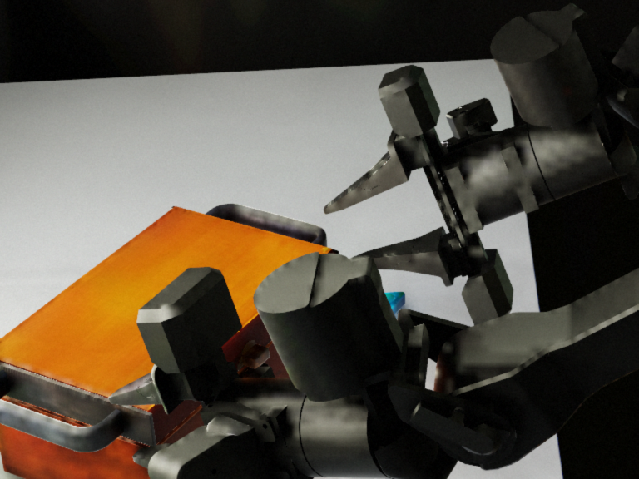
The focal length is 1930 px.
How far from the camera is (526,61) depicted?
1259 mm

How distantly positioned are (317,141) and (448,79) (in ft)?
0.54

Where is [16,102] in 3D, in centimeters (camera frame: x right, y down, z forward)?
(-28.4, -12.8, 180.6)

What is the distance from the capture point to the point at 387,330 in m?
1.03

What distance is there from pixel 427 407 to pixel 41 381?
12.72 inches

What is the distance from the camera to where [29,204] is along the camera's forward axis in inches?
64.39

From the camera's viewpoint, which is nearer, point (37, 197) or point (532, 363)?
point (532, 363)

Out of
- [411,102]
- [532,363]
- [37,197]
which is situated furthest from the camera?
[37,197]

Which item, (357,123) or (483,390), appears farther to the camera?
(357,123)

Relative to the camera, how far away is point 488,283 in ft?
4.41

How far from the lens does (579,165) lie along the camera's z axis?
4.306 ft

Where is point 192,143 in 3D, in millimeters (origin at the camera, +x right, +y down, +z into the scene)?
(-113, -85, 1712)

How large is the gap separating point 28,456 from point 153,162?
0.45 metres

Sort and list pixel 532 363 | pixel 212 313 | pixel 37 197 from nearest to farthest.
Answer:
1. pixel 532 363
2. pixel 212 313
3. pixel 37 197

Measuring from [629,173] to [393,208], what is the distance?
0.30 m

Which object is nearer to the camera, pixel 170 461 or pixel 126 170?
pixel 170 461

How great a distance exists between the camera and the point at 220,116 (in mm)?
1755

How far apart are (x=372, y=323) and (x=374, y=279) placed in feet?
0.08

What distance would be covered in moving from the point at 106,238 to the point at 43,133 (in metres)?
0.21

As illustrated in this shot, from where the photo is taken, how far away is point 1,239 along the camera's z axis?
1.59 metres

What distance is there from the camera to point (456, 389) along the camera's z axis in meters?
1.02

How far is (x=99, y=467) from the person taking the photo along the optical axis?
1251mm

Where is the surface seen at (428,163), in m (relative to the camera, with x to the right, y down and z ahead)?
(0.076, -0.053, 1.331)
